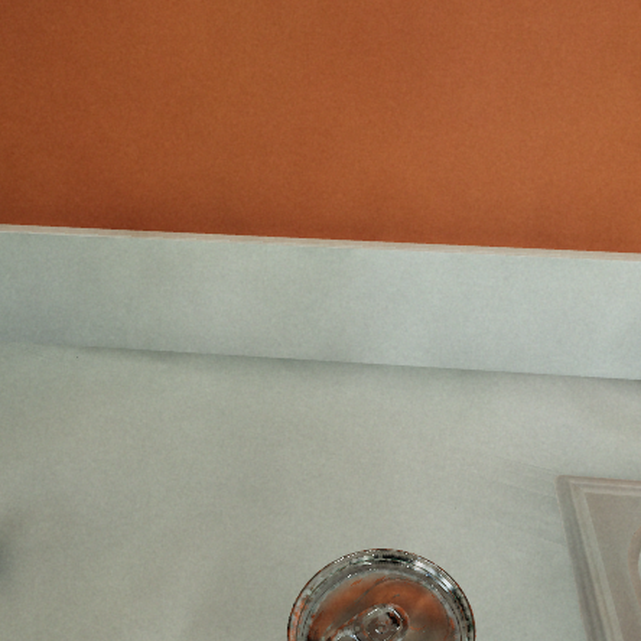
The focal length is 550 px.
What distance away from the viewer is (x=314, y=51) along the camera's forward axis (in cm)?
39.1

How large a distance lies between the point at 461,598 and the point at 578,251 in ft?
1.06

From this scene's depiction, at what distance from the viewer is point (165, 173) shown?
0.45 meters

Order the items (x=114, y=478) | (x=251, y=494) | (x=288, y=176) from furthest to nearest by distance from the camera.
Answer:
(x=288, y=176), (x=114, y=478), (x=251, y=494)

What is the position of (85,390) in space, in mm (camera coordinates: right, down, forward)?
(-181, 58, 459)

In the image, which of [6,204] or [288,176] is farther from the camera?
[6,204]

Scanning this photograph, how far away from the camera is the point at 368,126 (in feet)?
1.32

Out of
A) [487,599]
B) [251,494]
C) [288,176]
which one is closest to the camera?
[487,599]

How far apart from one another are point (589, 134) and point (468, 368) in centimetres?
19.4

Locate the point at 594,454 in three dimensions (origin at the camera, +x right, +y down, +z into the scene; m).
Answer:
(0.187, 0.091, 0.349)

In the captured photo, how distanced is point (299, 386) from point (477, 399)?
14.1 cm

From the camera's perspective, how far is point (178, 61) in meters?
0.41

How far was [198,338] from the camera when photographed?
0.49m

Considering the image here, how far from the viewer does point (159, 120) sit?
43.6 cm

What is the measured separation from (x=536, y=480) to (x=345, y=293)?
0.669 ft

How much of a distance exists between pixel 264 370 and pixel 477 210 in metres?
0.21

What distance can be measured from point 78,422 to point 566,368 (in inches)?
14.90

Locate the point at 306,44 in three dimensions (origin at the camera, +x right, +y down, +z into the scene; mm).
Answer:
(-5, -177, 390)

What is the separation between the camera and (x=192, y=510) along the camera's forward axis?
1.095 ft

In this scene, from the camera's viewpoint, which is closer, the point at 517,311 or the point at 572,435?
the point at 572,435

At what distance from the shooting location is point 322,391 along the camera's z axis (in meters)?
0.44

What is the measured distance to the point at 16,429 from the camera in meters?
0.42

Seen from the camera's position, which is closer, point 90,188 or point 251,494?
point 251,494
